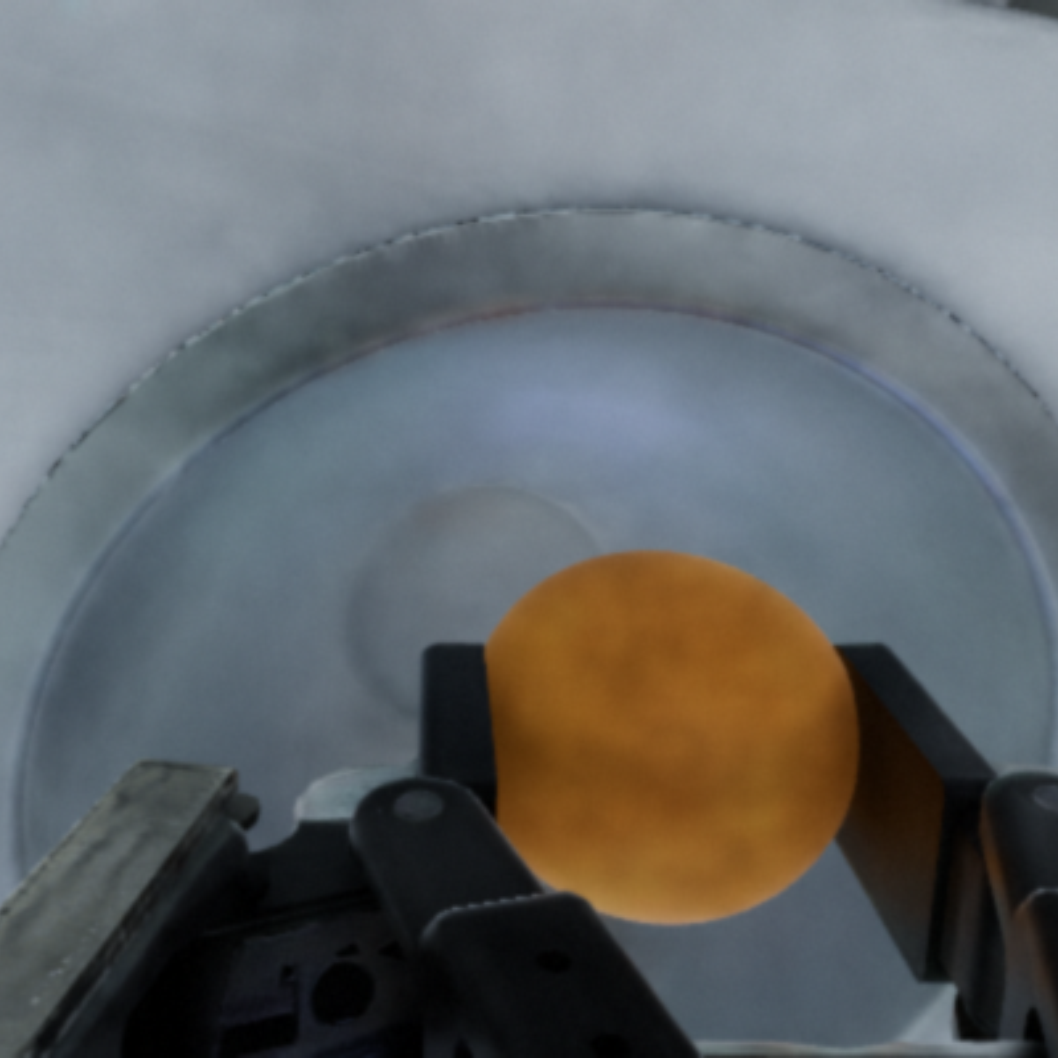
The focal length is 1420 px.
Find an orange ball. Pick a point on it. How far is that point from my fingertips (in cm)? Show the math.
Where the fingertips would meet: at (646, 712), depth ≈ 17.1 cm
Orange ball: at (667, 786), depth ≈ 14.3 cm
Forward = object depth - fingertip depth = 14.3 - 17.1 = -2.8 cm
Right of the fingertips ≈ -0.2 cm
Down from the fingertips ≈ 0.4 cm
Total distance = sqrt(forward^2 + right^2 + down^2) = sqrt((-2.8)^2 + (-0.2)^2 + 0.4^2) = 2.8 cm
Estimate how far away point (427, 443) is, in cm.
23.2
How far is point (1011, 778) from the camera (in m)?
0.127
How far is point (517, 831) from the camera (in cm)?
15.4
